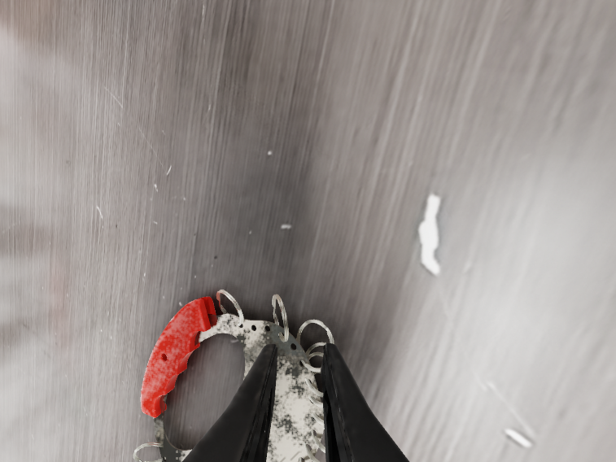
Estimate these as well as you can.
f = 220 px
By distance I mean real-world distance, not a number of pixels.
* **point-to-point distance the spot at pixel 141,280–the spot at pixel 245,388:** 6 inches.
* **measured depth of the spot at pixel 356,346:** 4 inches.
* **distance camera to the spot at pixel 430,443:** 4 inches.
